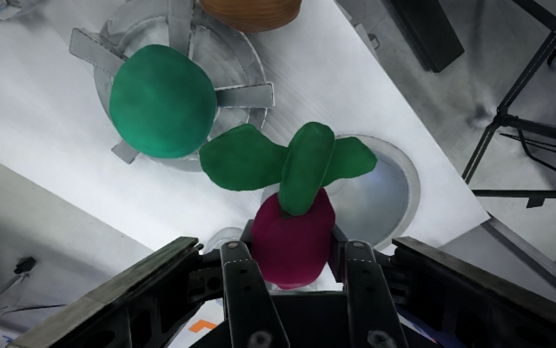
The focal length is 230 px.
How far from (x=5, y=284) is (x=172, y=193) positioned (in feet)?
3.73

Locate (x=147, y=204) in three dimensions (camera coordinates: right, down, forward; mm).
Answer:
(-138, 32, 238)

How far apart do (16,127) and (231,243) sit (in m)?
0.24

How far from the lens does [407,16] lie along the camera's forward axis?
0.50 metres

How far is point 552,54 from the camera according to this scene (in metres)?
0.57

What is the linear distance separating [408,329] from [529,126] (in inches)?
28.11

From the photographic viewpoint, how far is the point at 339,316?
0.06m

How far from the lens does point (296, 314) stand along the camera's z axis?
65mm

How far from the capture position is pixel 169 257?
8.4 centimetres

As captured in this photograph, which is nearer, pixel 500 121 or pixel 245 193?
pixel 245 193

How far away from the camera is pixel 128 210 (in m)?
0.24

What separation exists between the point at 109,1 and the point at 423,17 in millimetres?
604

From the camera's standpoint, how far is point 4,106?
0.19m

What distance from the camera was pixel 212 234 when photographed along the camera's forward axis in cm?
25.8

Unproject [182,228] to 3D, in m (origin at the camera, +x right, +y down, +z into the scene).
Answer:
(-0.107, 0.061, 0.253)

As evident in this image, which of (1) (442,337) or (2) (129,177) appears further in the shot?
(2) (129,177)

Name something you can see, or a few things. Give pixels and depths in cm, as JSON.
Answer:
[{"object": "green ball", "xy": [156, 108], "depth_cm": 12.2}]

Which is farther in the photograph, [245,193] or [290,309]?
[245,193]
